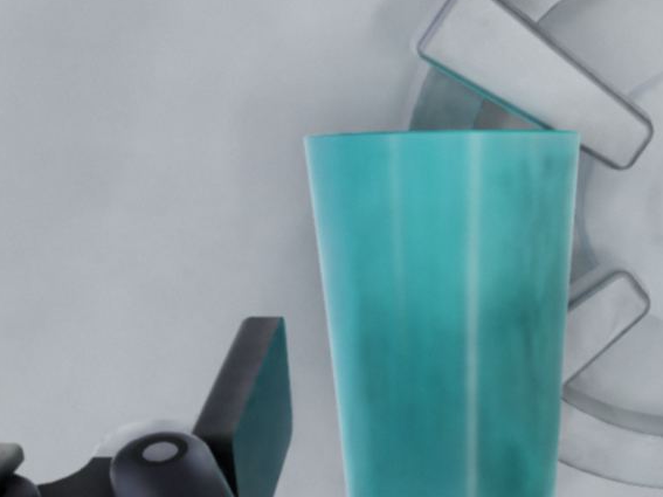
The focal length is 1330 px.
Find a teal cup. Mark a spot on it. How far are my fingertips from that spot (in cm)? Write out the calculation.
Where the fingertips would meet: at (491, 360), depth: about 21.2 cm
Teal cup: at (448, 401), depth: about 22.2 cm
Forward = object depth - fingertip depth = 22.2 - 21.2 = 1.0 cm
Right of the fingertips: about -0.7 cm
Down from the fingertips: about 0.7 cm
Total distance = sqrt(forward^2 + right^2 + down^2) = sqrt(1.0^2 + (-0.7)^2 + 0.7^2) = 1.4 cm
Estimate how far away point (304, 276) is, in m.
0.279
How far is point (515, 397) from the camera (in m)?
0.225
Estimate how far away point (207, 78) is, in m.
0.264
